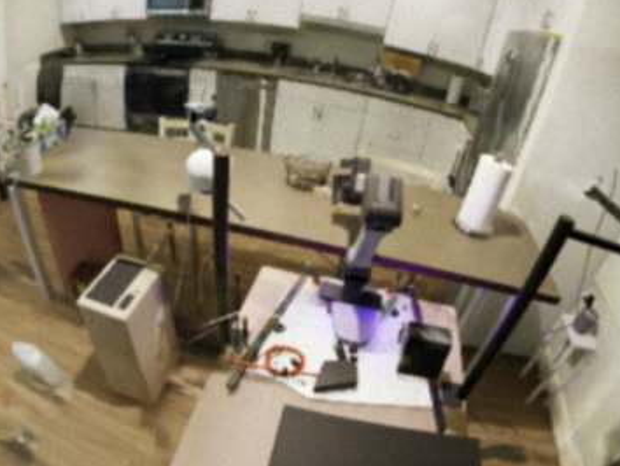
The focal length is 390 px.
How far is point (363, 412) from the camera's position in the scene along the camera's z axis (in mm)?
876

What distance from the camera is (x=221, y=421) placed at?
814 millimetres

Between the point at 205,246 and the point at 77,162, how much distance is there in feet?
4.036

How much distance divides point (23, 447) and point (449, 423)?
182.2cm

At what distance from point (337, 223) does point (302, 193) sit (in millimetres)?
234

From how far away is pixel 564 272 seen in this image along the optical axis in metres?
1.746

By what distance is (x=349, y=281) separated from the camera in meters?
1.117

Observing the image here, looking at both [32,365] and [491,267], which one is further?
[32,365]

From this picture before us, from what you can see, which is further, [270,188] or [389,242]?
[270,188]

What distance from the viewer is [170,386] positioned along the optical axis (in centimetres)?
170.8

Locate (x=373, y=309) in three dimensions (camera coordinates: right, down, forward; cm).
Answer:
(19.2, 23.0, 113.9)

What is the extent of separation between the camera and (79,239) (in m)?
1.835

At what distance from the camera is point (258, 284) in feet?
4.036

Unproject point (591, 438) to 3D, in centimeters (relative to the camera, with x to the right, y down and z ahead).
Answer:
(134.0, 97.6, 131.1)

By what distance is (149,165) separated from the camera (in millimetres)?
1591

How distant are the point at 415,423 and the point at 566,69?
4.855 ft

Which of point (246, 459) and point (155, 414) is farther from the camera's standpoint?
point (155, 414)
